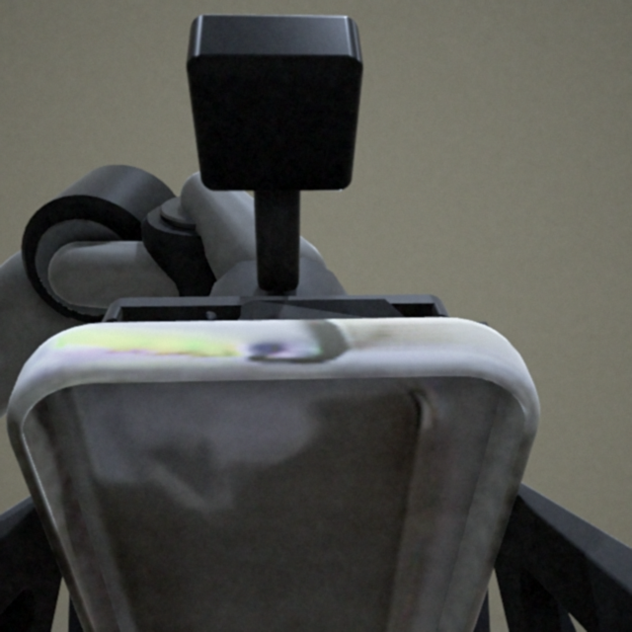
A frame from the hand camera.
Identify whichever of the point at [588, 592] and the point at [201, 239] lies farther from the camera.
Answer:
the point at [201, 239]
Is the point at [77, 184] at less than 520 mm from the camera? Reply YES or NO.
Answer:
YES
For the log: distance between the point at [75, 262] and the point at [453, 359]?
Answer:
232 mm
